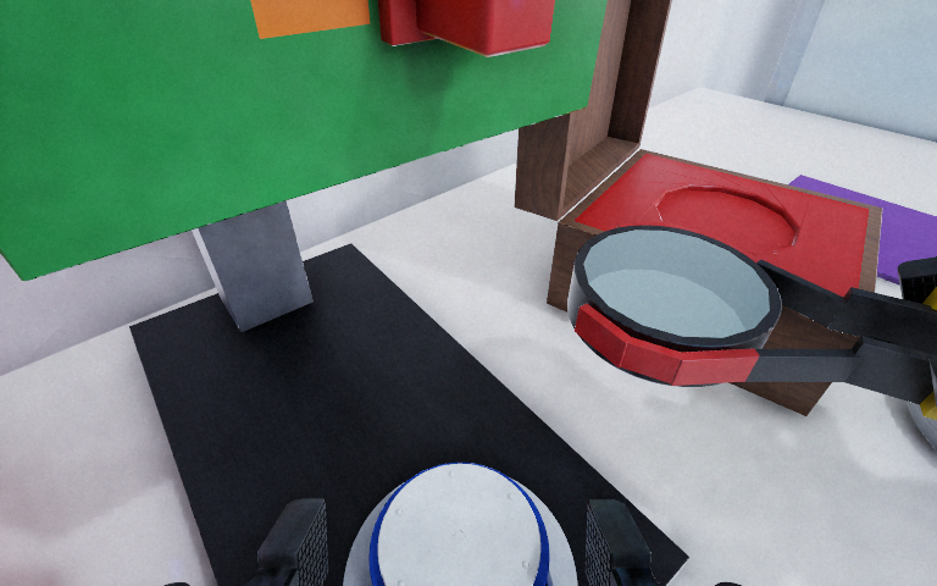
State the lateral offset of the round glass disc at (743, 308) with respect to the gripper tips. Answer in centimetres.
right: 7.3 centimetres
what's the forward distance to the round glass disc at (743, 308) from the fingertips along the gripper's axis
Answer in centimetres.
2.4 centimetres
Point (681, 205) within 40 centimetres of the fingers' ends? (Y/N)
Y
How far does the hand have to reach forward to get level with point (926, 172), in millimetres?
261 millimetres
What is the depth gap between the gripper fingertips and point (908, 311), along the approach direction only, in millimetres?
20 millimetres
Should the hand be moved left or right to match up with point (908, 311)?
right
